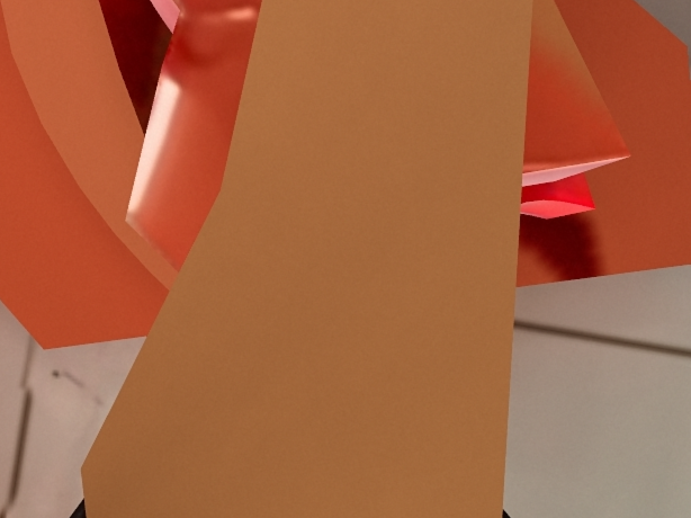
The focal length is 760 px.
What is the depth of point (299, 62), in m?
0.108
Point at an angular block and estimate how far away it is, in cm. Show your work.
Position in the image: (391, 50)
Endpoints: (156, 316), (513, 337)
Span in pixels = √((513 − 156)² + (337 − 316)²) = 358 px
Actual span ≈ 5.2 cm
Distance = focal length × actual span ÷ span in pixels = 760 × 5.2 ÷ 358 = 11.0 cm
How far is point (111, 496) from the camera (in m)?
0.111
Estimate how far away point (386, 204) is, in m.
0.109
